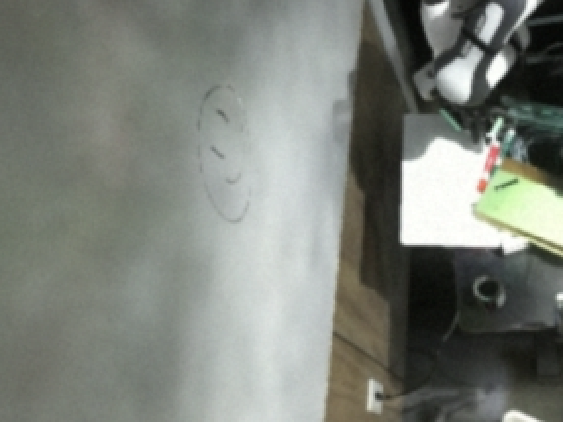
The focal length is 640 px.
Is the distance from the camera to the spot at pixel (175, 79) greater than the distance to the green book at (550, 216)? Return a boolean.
False
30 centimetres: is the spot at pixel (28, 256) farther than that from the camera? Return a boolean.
True
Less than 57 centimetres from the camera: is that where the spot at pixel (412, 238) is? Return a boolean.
False
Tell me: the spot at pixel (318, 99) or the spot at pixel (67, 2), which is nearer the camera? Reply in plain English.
Between the spot at pixel (318, 99) and the spot at pixel (67, 2), the one closer to the camera is the spot at pixel (67, 2).
